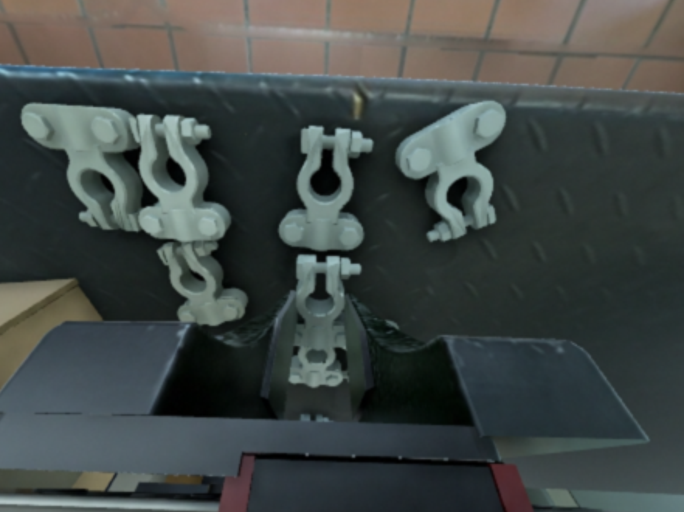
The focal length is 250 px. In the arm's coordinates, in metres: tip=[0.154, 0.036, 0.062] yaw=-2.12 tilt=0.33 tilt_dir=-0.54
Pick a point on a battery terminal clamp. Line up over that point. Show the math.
Battery terminal clamp: at (58, 128)
Where the gripper would land: (320, 267)
Error right in the picture ~ -0.123 m
Error up in the picture ~ 0.079 m
Picture right, in the arm's axes = (cos(yaw), sin(yaw)) = (cos(-2.12), sin(-2.12)) = (-0.522, -0.853)
Picture up, in the arm's axes = (-sin(yaw), cos(yaw)) = (0.853, -0.522)
Move = error right * picture right + error up * picture up = -0.123 * (-0.522, -0.853) + 0.079 * (0.853, -0.522) = (0.132, 0.064) m
New position = tip + move = (0.154, 0.036) + (0.132, 0.064) = (0.286, 0.100) m
Length of the move = sqrt(0.132**2 + 0.064**2) = 0.147 m
Lined up before moving (within 0.02 m)? 0.147 >= 0.02, so no
